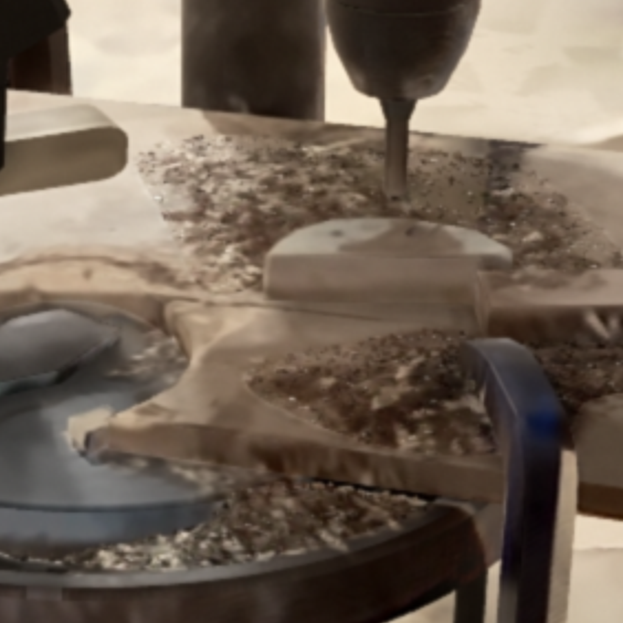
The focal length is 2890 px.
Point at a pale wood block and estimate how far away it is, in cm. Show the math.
Pixel: (49, 133)
Edges: (28, 112), (40, 189)
Size in pixels = sqrt((40 - 28)^2 + (189 - 112)^2) = 78 px
Actual size ≈ 2.9 cm
Depth = focal length * actual size / size in pixels = 2890 * 2.9 / 78 = 107.4 cm
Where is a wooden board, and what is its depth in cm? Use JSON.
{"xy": [438, 272], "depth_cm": 100.5}
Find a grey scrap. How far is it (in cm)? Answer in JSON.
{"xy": [43, 350], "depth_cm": 100.1}
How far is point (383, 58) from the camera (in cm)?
94.4
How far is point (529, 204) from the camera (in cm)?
108.3
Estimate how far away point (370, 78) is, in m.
0.953
